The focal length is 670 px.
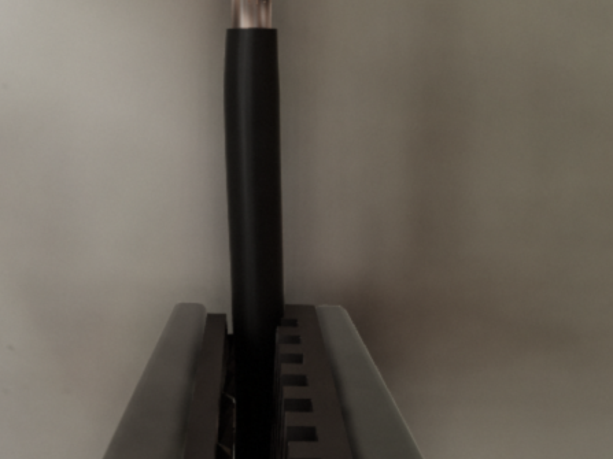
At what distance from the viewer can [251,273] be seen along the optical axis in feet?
0.201

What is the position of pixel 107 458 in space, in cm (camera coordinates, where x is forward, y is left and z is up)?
(3.9, 1.2, -1.4)

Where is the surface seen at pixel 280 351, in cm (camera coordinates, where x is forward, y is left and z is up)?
(5.6, 0.2, -1.0)

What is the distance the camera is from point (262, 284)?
0.062 meters

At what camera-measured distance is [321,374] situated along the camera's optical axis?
5.2 cm

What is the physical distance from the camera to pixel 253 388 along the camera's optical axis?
6.4cm

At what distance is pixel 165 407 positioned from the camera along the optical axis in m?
0.046

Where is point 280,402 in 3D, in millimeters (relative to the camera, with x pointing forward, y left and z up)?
(53, 2, -14)

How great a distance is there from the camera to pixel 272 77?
5.8cm

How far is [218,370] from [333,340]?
0.011 metres

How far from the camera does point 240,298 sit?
6.2 centimetres

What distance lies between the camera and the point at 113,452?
0.129ft

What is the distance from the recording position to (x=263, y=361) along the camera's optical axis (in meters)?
0.063
